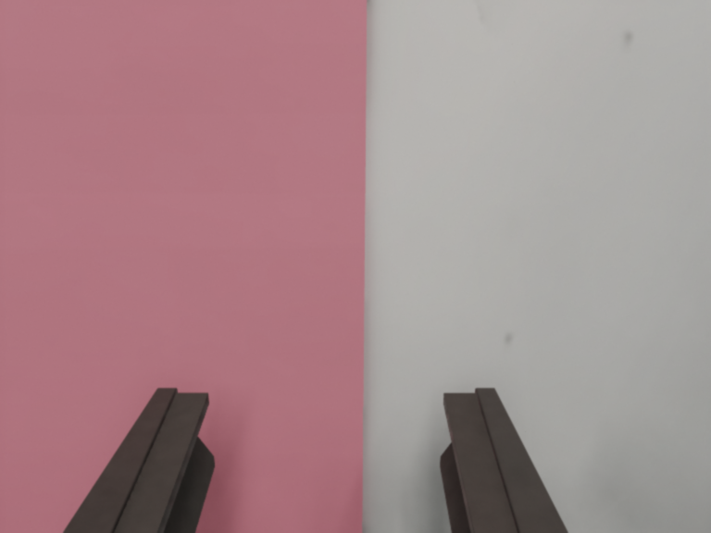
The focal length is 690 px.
**please estimate depth for point column 70, row 365
Measure in millimeters.**
226 mm

**Distance to point column 201, row 142 exceeds distance to point column 516, row 505 by how much (millimeters)?**
101 mm

**What's the distance to point column 642, row 482 from the camera position (millimeters)?**
216 mm

**At what distance from the camera does point column 425, row 190 appear (millimeters)?**
224 mm

